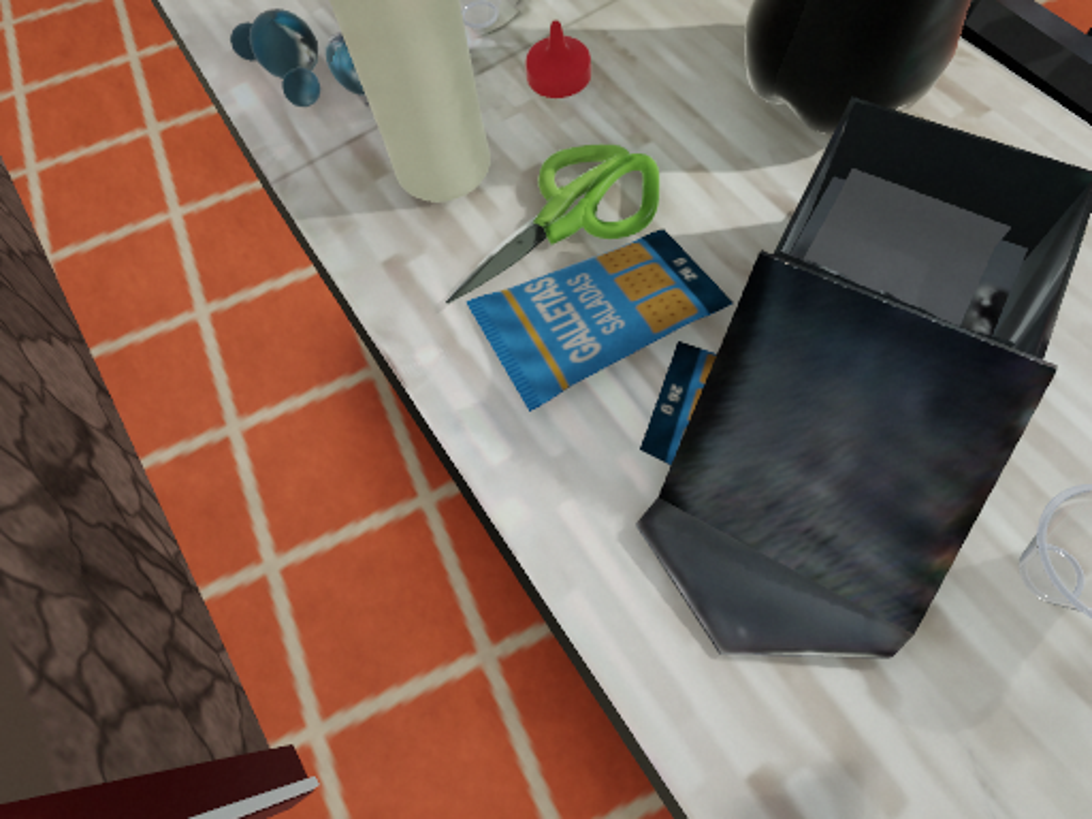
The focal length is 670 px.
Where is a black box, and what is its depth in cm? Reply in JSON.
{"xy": [907, 431], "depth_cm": 25.1}
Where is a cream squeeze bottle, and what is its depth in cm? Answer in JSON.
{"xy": [448, 150], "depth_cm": 34.0}
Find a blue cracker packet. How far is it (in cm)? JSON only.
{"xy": [583, 340], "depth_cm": 32.1}
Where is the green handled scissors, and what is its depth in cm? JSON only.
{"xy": [564, 225], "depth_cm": 35.0}
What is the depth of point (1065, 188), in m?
0.269
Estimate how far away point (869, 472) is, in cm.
25.9
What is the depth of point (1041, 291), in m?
0.261
